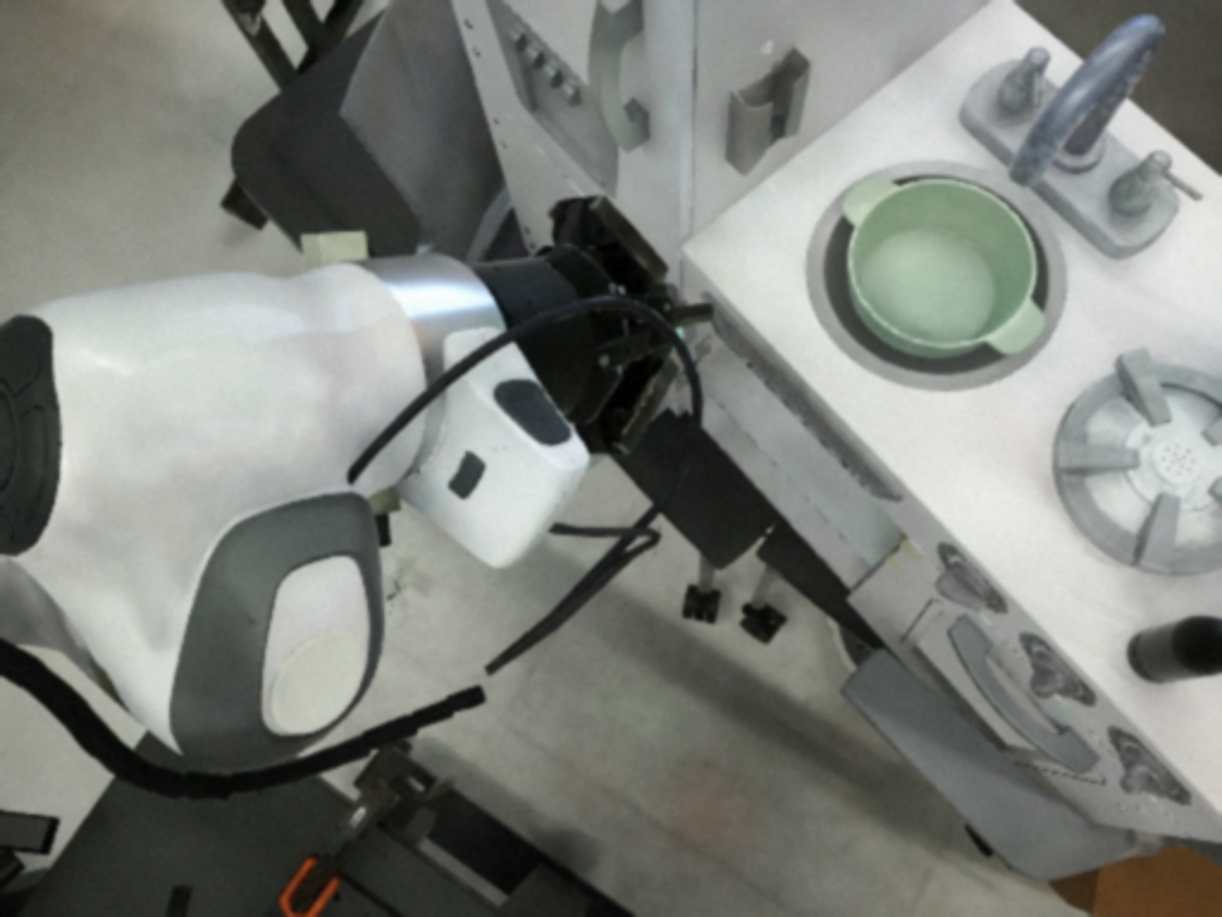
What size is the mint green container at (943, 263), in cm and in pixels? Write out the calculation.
Real size ≈ 11.9 cm
Edges: (847, 269), (1035, 262)
Apparent size = √((1035 - 847)² + (269 - 262)²) = 188 px
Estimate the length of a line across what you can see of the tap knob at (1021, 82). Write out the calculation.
Real size ≈ 4.2 cm
Edges: (1016, 114), (1027, 52)
Apparent size = √((1027 - 1016)² + (114 - 52)²) = 63 px
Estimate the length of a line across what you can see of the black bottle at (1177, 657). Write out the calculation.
Real size ≈ 3.3 cm
Edges: (1171, 621), (1181, 680)
Apparent size = √((1181 - 1171)² + (680 - 621)²) = 60 px
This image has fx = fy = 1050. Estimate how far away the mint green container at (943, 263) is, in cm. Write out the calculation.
Distance from the camera = focal length × real size / apparent size = 1050 × 11.9 / 188 = 66.5 cm
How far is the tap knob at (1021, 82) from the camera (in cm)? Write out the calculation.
Distance from the camera = focal length × real size / apparent size = 1050 × 4.2 / 63 = 70.0 cm
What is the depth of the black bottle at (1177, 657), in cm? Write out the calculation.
Distance from the camera = focal length × real size / apparent size = 1050 × 3.3 / 60 = 57.8 cm
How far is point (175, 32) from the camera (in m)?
1.825
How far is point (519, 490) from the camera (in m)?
0.389
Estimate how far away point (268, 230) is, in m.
1.718
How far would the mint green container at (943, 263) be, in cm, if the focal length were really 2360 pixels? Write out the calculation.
Distance from the camera = focal length × real size / apparent size = 2360 × 11.9 / 188 = 149.4 cm
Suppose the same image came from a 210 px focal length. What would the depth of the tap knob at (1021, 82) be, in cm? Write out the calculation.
Distance from the camera = focal length × real size / apparent size = 210 × 4.2 / 63 = 14.0 cm
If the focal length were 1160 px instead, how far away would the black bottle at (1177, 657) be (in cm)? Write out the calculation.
Distance from the camera = focal length × real size / apparent size = 1160 × 3.3 / 60 = 63.8 cm
